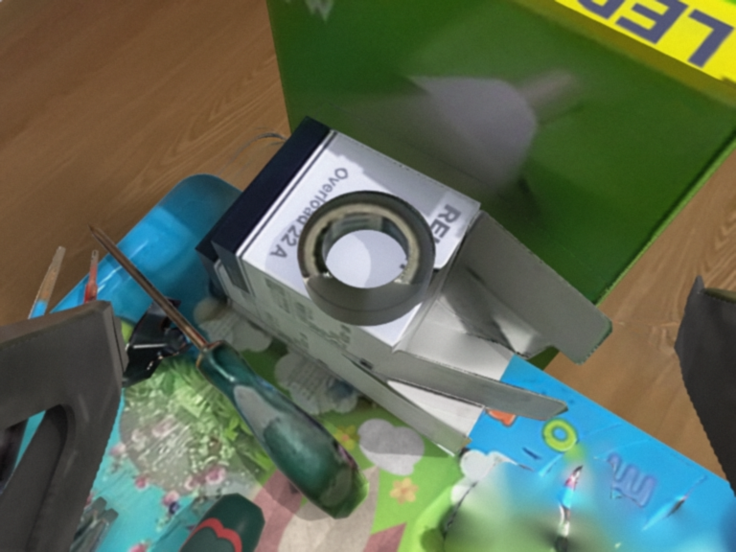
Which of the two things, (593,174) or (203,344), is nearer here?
(593,174)

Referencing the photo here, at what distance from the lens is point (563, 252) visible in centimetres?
32.2

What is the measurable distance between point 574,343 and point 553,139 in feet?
0.29

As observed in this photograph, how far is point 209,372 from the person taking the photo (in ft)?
1.03

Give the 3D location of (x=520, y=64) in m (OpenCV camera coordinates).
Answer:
(0.061, -0.084, 0.244)

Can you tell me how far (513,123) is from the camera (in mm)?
272

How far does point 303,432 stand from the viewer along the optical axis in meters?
0.29

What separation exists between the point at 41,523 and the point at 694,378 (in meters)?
0.10

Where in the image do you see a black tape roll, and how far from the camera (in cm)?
(342,221), 25.1 cm

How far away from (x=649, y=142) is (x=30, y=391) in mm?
227

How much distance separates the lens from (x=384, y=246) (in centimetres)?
26.3

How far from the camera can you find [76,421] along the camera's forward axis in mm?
83

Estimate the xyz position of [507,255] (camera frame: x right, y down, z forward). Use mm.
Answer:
(60, -9, 264)

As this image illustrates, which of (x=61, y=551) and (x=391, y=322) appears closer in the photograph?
(x=61, y=551)

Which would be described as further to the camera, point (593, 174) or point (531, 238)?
point (531, 238)

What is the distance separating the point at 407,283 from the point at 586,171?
9.8 cm

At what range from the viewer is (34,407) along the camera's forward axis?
0.07 meters

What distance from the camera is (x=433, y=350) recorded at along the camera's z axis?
28.7 centimetres
